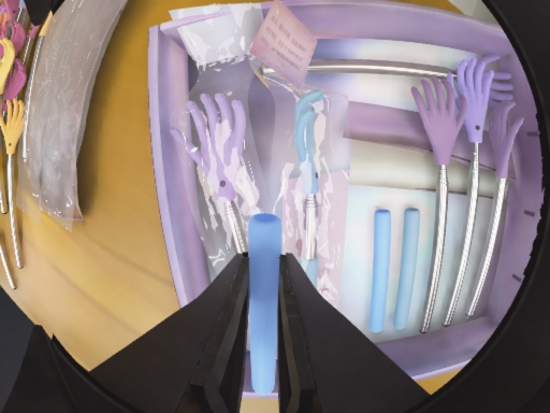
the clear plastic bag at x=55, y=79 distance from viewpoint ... 15.1 cm.
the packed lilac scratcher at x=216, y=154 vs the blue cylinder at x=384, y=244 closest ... The packed lilac scratcher.
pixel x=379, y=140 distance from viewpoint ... 16.5 cm.
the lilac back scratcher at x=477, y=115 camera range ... 14.5 cm.
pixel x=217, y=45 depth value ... 13.1 cm.
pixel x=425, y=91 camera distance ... 14.2 cm.
